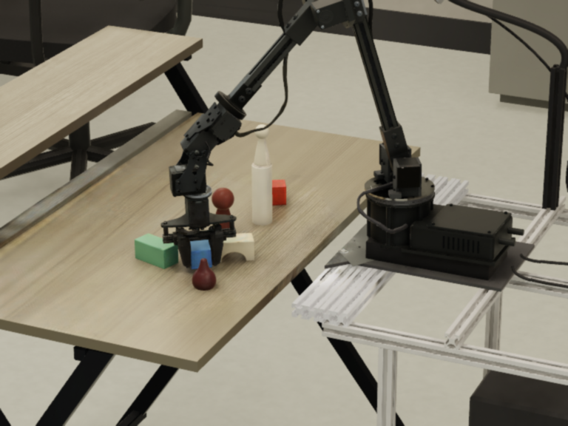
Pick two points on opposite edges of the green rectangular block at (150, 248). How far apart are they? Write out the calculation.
Actual size ≈ 6.5 cm
Edge pixels: (134, 242), (178, 259)
Size in pixels = √((178 - 134)² + (259 - 242)²) = 47 px
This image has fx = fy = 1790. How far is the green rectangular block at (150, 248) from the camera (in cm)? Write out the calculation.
Depth = focal length × actual size / size in pixels = 1790 × 6.5 / 47 = 247.6 cm
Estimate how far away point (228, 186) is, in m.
2.733
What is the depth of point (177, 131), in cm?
295.2
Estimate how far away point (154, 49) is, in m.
2.921
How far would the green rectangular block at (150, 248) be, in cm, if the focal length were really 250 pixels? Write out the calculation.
Depth = focal length × actual size / size in pixels = 250 × 6.5 / 47 = 34.6 cm
